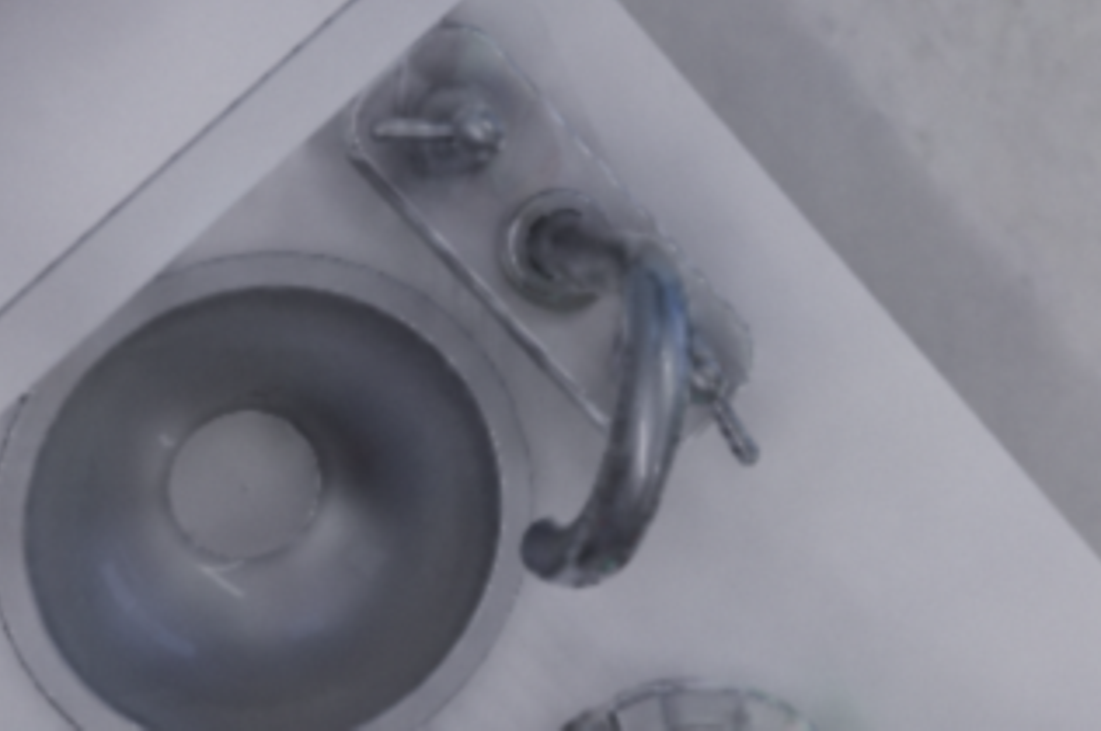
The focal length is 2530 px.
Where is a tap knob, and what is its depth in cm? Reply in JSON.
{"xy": [437, 134], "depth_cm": 73.5}
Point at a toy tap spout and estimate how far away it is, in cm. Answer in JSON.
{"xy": [597, 523], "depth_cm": 66.1}
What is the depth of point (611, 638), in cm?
82.3
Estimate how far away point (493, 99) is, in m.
0.77
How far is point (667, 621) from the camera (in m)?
0.83
